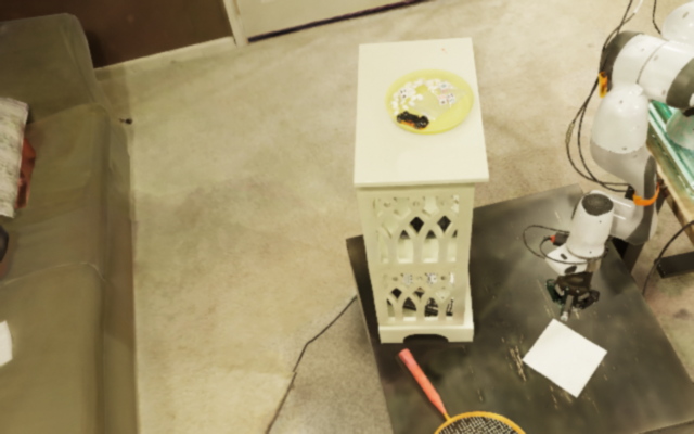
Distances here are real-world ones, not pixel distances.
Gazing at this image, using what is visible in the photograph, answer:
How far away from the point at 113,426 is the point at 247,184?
116.3 centimetres

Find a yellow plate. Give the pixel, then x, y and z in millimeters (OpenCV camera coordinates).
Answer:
(451, 123), at (214, -192, 1279)

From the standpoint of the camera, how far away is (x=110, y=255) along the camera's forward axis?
2305 millimetres

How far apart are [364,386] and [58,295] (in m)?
1.047

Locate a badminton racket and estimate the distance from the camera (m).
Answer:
(405, 354), 1.745 m

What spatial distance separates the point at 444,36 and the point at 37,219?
2.078m

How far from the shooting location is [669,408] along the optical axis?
1612 millimetres

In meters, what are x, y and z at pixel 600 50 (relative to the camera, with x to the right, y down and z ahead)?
(1.214, -0.798, 2.992)

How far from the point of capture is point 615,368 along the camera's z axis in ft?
5.544

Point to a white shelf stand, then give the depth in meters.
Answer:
(410, 183), 1.213 meters

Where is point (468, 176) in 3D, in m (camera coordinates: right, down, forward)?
(0.234, -0.078, 1.195)

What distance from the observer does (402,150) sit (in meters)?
1.252

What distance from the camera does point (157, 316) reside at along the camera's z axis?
2391 millimetres

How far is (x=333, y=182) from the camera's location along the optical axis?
105.76 inches

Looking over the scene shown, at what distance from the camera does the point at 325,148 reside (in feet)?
9.221

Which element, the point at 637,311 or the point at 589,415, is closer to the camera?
the point at 589,415

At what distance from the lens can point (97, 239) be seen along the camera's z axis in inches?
86.92

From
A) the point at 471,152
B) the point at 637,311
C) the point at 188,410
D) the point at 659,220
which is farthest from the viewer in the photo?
the point at 659,220

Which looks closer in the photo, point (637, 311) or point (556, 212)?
point (637, 311)

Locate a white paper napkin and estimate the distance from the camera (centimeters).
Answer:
(568,368), 170.2 centimeters

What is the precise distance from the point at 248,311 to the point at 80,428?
2.420ft

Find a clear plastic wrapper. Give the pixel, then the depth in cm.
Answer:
(445, 93), 130.4 cm
